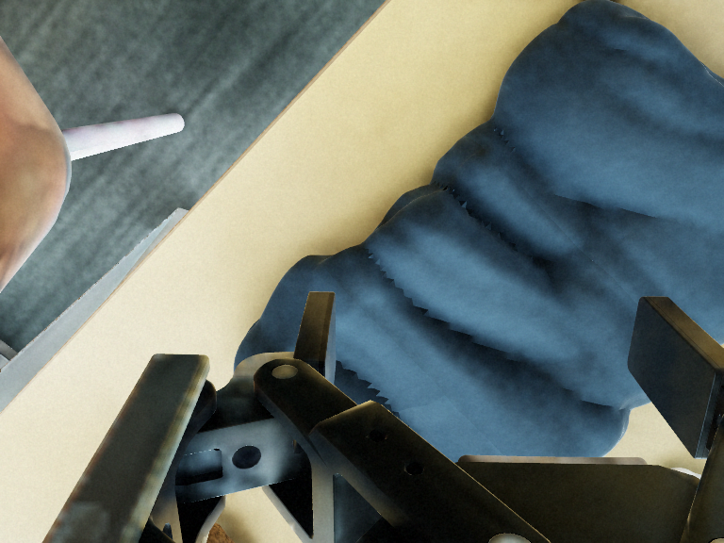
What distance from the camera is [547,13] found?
0.216 metres

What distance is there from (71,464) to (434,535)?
0.899 feet

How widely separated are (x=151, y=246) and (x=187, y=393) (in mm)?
867

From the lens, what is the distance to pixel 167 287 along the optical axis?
0.260 meters

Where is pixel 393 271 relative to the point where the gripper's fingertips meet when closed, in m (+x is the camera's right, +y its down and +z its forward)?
(-0.022, -0.011, 0.037)

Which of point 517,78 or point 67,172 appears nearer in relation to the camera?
point 517,78

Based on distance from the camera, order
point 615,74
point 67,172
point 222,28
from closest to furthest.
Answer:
point 615,74, point 67,172, point 222,28

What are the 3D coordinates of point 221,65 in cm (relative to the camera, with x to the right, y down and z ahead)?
(-21.6, -31.6, 94.5)

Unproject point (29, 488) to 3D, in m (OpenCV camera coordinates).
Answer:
(-0.164, 0.107, 0.303)

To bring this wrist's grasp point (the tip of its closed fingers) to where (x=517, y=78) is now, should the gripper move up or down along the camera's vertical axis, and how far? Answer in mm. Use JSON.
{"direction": "up", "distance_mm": 76}

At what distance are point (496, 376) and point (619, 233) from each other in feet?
0.210

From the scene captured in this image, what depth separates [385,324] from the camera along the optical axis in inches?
8.35

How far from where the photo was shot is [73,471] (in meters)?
0.298

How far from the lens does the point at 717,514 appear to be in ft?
0.256

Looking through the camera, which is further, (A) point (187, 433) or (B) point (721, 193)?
(B) point (721, 193)

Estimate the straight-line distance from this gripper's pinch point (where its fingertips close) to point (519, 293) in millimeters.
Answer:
36

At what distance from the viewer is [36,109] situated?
1.894 ft

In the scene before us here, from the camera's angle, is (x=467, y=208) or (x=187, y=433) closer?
(x=187, y=433)

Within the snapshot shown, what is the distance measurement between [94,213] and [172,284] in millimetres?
870

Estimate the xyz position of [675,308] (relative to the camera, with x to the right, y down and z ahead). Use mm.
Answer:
(76, 9, 149)

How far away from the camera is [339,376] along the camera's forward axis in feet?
0.754

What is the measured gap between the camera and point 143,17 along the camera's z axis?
36.35 inches

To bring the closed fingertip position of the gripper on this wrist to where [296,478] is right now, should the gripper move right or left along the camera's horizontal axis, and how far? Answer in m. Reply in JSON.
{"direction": "left", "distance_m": 0.045}

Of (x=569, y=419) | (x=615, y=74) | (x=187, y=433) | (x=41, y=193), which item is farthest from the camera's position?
(x=41, y=193)

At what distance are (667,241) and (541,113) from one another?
0.197 ft

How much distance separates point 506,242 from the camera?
0.701 ft
